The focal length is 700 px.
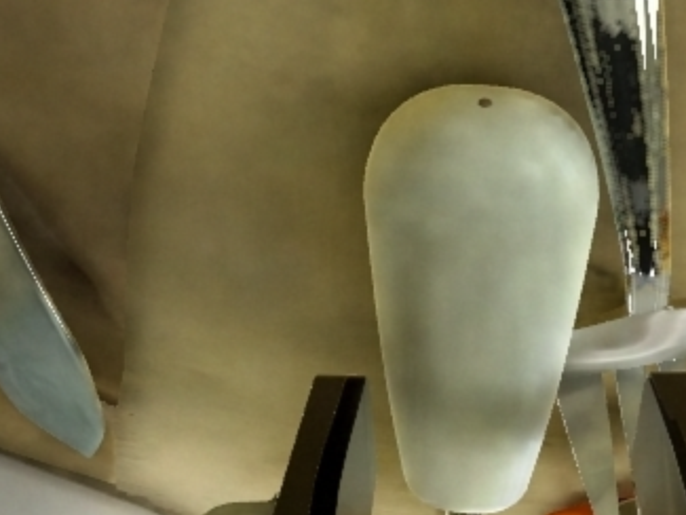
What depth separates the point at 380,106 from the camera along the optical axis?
85mm

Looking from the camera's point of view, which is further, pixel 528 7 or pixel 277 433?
pixel 277 433

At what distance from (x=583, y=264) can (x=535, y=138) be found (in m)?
0.021

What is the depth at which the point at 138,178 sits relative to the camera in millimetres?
100

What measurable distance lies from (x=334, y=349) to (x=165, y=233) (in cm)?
3.9

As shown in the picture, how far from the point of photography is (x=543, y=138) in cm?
7.0

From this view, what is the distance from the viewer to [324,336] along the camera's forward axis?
12.6 cm

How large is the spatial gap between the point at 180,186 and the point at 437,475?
75mm

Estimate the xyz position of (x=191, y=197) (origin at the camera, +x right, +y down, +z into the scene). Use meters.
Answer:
(-0.023, -0.009, 0.102)

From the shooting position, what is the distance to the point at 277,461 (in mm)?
175

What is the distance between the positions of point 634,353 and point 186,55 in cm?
9.3

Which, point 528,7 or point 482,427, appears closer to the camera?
point 528,7

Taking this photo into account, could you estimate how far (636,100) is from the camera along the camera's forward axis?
2.65 inches

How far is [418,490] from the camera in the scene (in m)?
0.144

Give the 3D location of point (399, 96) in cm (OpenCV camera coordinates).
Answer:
(0.7, -2.0, 8.3)

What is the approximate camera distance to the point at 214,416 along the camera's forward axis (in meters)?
0.158

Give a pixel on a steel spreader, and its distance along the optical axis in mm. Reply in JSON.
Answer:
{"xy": [41, 385], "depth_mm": 113}

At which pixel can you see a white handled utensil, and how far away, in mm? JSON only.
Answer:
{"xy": [475, 218], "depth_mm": 74}

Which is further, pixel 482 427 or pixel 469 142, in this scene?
pixel 482 427
